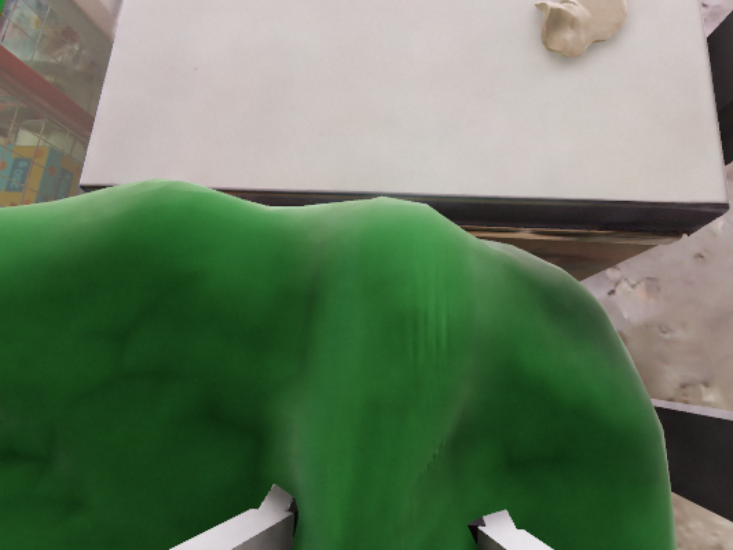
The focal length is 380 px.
depth of the point at 73,256 (cm): 8.7
the point at 641,4 z distance from camera (cm): 49.6
the point at 37,282 camera distance (cm): 8.6
depth reading for the point at 488,488 (cm): 6.8
Euclidean the point at 641,4–the point at 37,282 (cm): 69.9
the point at 446,146 camera distance (cm): 47.8
